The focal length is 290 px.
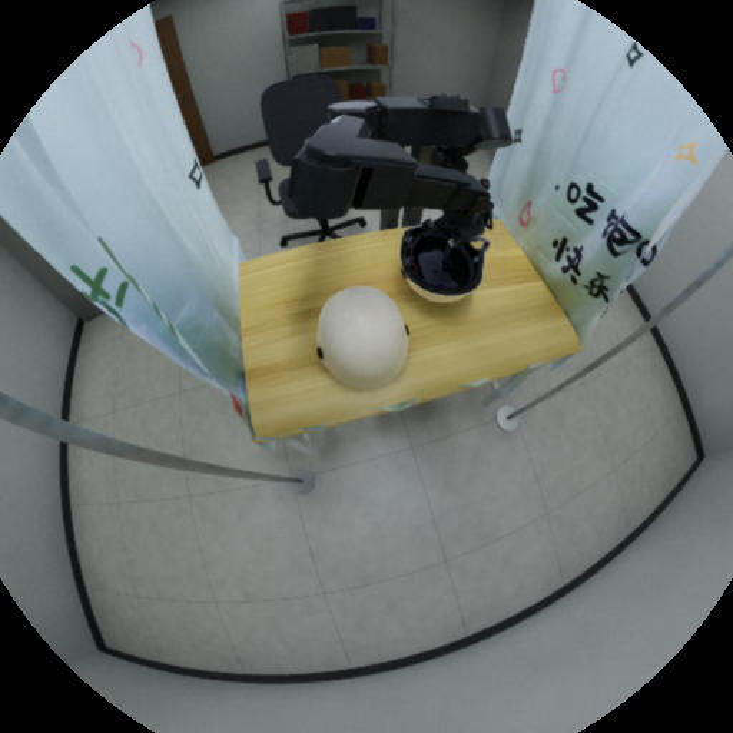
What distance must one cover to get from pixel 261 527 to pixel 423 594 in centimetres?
84.5

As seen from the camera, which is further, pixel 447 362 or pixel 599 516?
pixel 599 516

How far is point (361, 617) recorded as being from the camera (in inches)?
40.29

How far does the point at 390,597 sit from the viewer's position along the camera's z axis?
1.069m

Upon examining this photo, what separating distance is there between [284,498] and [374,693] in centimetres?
105.1

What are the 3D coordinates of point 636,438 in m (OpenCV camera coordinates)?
(1.827, 0.489, 1.330)

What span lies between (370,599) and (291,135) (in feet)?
8.119

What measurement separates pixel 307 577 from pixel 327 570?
10.7 cm

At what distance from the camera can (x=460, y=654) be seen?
32.48 inches

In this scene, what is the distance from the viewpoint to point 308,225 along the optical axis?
199.0 centimetres

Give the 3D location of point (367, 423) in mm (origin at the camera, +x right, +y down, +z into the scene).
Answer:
(4, 278, 1416)

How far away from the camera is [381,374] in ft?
2.179

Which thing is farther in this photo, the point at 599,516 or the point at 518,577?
the point at 599,516

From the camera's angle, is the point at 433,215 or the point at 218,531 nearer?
the point at 218,531

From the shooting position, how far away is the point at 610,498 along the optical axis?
119.5cm

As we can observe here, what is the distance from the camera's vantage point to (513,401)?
4.773 feet

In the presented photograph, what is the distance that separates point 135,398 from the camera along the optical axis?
4.736ft

